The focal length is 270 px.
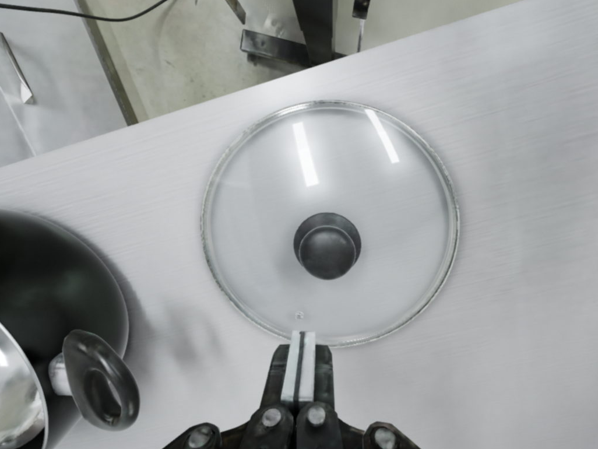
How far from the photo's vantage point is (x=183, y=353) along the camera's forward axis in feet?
1.086

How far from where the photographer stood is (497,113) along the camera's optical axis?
22.0cm

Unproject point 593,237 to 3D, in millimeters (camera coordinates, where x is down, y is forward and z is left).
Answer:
(11, 239, -288)

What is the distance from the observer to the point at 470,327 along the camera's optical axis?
28.1cm

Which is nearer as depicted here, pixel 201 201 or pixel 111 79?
pixel 201 201

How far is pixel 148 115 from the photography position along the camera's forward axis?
46.14 inches

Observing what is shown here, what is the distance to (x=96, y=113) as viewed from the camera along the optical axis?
95.8 cm

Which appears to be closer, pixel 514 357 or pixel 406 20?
pixel 514 357

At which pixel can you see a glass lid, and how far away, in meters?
(341, 181), 0.226 meters

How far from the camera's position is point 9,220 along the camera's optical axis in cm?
26.0

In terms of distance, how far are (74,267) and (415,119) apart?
1.083ft

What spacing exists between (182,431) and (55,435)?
0.161 m

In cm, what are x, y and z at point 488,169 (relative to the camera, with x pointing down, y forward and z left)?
(-5.2, 23.4, -17.7)

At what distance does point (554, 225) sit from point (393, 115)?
0.629ft

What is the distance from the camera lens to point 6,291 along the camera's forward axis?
216 mm

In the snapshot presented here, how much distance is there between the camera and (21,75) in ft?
2.414

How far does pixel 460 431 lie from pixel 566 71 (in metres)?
0.396
